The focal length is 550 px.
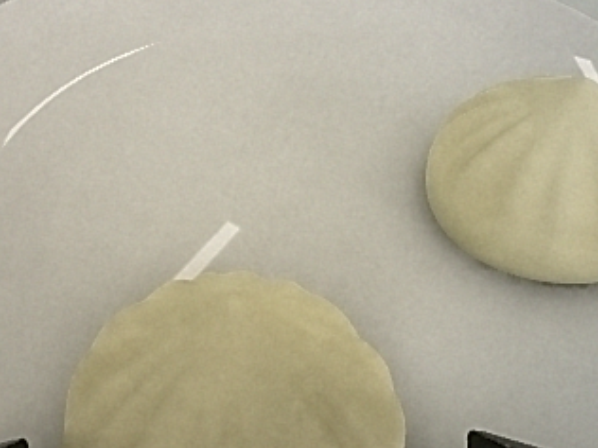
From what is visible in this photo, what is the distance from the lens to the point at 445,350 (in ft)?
0.56

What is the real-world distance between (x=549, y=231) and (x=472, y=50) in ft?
0.44

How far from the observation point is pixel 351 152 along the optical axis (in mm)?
224

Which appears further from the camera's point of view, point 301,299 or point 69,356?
point 69,356

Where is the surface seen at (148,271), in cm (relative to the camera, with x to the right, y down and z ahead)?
(-5.0, 1.5, 18.0)

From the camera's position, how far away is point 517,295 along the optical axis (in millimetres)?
185

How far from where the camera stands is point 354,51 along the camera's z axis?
272 mm

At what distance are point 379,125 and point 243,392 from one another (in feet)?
0.52

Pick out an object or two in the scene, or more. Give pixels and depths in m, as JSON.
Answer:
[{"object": "white baozi", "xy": [545, 159], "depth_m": 0.168}]

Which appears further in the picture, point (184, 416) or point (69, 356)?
point (69, 356)

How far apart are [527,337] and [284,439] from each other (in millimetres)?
102

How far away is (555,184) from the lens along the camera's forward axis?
16.7cm

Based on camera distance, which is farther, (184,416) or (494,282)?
(494,282)

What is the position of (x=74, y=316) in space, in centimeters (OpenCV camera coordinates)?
(-7.0, 2.8, 16.7)

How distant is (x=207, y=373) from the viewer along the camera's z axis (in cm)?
10.3

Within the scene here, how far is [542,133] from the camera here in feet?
0.56

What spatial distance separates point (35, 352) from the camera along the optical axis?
6.15 inches

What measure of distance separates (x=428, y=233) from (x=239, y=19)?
0.516 feet
